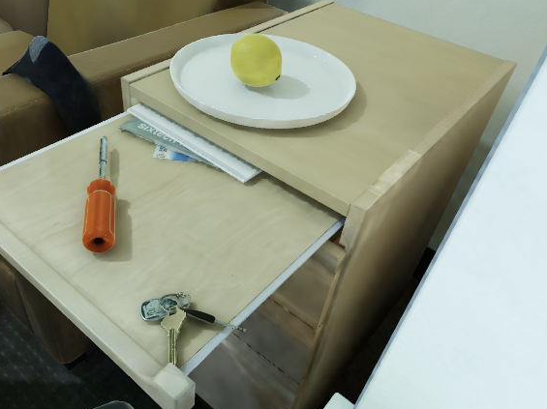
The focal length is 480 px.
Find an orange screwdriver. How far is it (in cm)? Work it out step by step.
Location: (95, 203)
Edge pixels: (87, 194), (114, 194)
Span in pixels = 114 - 87 = 27 px
Real span ≈ 2.9 cm
Distance from the camera = focal length · real span / span in pixels = 480 · 2.9 / 27 = 51.6 cm
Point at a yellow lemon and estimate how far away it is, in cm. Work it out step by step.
Location: (259, 67)
Edge pixels: (256, 34), (256, 86)
Span in pixels = 86 - 34 = 52 px
Real span ≈ 6.8 cm
Distance from the camera = focal length · real span / span in pixels = 480 · 6.8 / 52 = 62.8 cm
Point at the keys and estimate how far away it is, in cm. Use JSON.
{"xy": [173, 324], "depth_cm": 40.6}
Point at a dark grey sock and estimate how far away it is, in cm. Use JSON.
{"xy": [43, 72], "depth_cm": 69.1}
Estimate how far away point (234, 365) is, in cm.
82.2
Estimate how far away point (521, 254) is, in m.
0.17
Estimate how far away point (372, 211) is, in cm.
51.5
